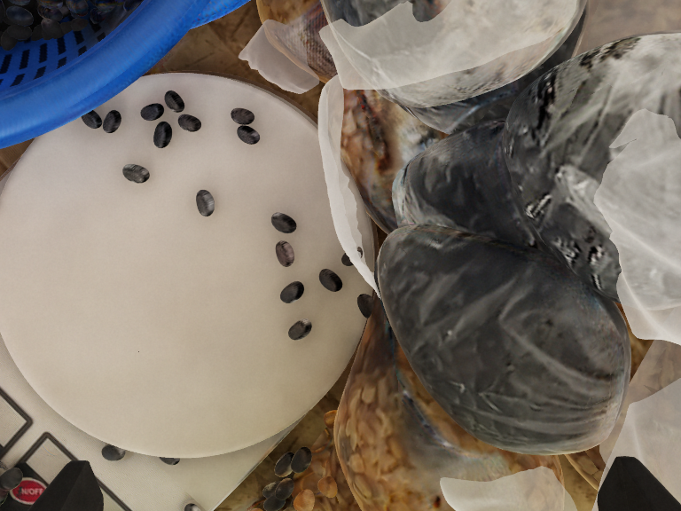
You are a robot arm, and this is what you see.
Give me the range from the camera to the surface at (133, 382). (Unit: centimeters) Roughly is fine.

Maybe 27 cm.

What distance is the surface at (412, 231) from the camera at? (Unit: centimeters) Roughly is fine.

Roughly 24 cm.

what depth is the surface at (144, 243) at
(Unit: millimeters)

Somewhere near 266 mm.

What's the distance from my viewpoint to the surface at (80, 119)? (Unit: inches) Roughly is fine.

10 in.

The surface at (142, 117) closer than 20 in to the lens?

yep

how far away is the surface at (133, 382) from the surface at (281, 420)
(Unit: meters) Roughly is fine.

I'd say 0.06 m.

